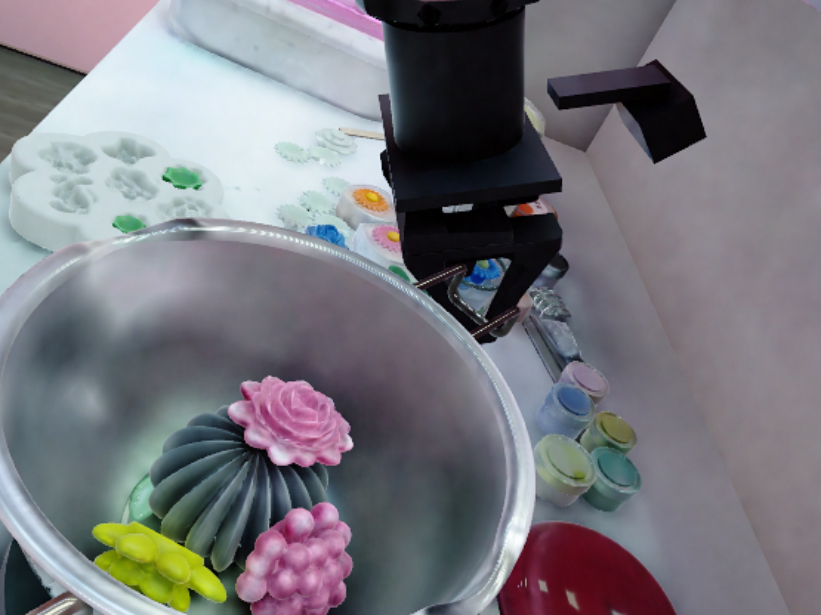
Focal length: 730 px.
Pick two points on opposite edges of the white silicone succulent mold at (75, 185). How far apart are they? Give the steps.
Real size ≈ 11.4 cm
Endpoints: (10, 198), (196, 163)
Size in the image = √((196 − 10)² + (198 − 163)²) = 189 px
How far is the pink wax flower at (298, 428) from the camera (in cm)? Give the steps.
Real size ≈ 3.7 cm
Endpoints: (241, 387), (340, 458)
Size in the image = √((340 − 241)² + (458 − 387)²) = 122 px
Depth = focal length × real size ÷ size in the image = 730 × 3.7 ÷ 122 = 22.1 cm
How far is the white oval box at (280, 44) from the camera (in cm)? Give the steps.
Real size ≈ 5.0 cm
Endpoints: (266, 76), (289, 26)
Size in the image = √((289 − 266)² + (76 − 26)²) = 55 px
Depth = focal length × real size ÷ size in the image = 730 × 5.0 ÷ 55 = 66.4 cm
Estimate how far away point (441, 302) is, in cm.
32.9
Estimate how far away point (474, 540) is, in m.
0.197
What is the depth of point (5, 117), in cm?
177.9
